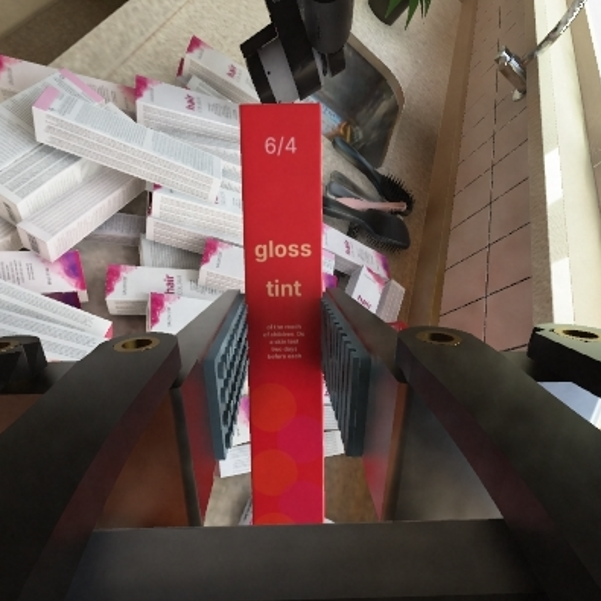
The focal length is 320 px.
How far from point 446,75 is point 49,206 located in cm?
116.5

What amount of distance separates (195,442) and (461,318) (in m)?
0.533

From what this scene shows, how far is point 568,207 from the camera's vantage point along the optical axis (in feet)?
1.598

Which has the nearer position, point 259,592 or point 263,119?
point 259,592

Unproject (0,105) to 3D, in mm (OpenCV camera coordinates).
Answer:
(-280, -170, 324)

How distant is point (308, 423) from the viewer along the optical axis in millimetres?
100

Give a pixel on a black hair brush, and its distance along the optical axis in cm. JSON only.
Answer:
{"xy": [396, 235], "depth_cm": 63.3}

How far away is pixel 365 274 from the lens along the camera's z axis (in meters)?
0.512

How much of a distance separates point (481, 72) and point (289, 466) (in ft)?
3.783

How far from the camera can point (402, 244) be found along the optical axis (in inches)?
24.88

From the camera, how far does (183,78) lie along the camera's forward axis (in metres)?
0.524

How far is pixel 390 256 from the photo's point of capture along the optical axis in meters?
0.648

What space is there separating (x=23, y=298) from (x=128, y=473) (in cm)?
29.9

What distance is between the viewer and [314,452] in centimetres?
9.9

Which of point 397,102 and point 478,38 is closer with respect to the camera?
point 397,102

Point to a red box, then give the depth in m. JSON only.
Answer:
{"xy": [271, 228], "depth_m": 0.105}

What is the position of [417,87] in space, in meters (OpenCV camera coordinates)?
(0.297, -0.522, 0.986)

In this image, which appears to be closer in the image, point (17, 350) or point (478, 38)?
point (17, 350)

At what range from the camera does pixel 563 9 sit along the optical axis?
3.175 feet
